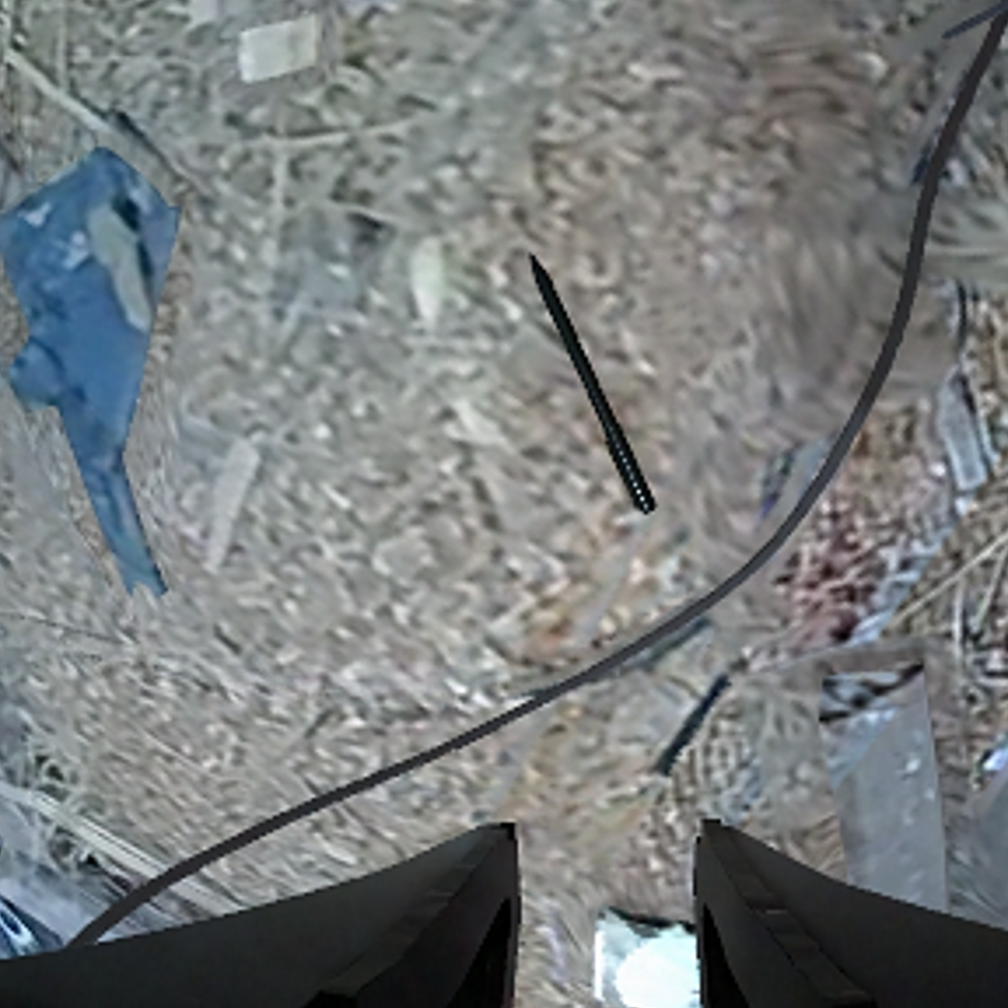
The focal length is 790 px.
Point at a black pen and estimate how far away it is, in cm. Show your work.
Position in the image: (614, 439)
Opposite edges: (530, 252), (649, 513)
Size in pixels = sqrt((649 - 530)**2 + (513 - 252)**2) = 287 px
True size ~ 13.5 cm
Distance = focal length * true size / size in pixels = 790 * 13.5 / 287 = 37.2 cm
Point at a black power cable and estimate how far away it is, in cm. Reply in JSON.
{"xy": [92, 929], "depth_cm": 18.8}
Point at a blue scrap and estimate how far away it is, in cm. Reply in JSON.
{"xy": [85, 351], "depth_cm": 43.7}
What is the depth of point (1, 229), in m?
0.434
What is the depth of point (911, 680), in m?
0.350
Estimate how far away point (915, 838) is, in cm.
34.6
